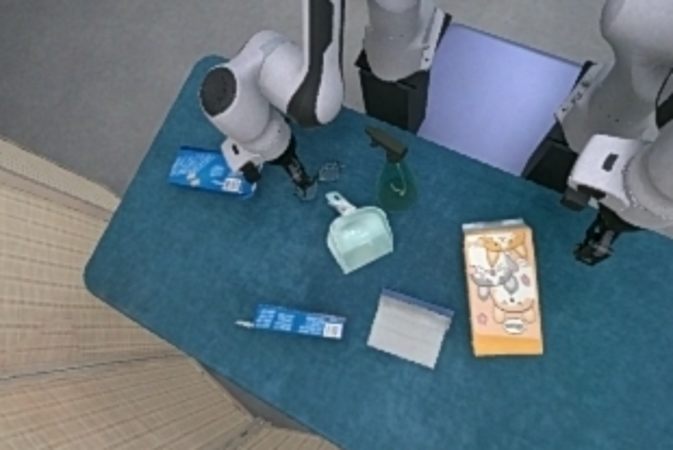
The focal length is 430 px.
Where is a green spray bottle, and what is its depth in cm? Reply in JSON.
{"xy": [404, 196], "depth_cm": 89.8}
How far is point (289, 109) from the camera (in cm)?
64.1
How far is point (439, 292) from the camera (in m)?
0.972
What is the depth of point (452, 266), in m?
0.975
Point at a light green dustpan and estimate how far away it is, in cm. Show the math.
Position in the image: (365, 235)
Opposite edges: (328, 234), (390, 231)
Size in the image = sqrt((390 - 328)^2 + (234 - 231)^2) = 62 px
Actual size: about 15.0 cm
Depth = focal length * actual size / size in the image = 430 * 15.0 / 62 = 104.0 cm
